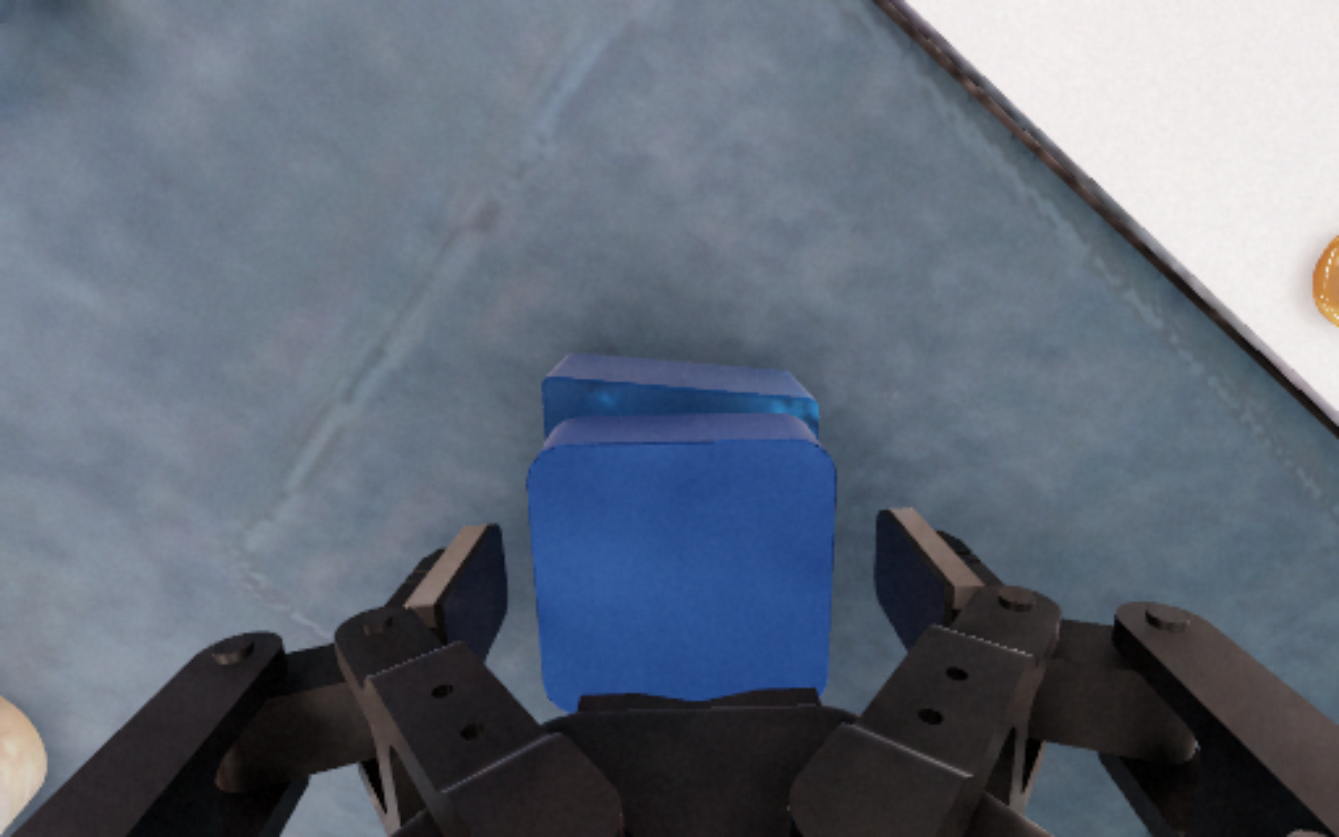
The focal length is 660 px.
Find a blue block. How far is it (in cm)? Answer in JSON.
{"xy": [626, 540], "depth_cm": 13.6}
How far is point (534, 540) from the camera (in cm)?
13.6
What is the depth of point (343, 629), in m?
0.102
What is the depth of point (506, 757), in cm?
6.7
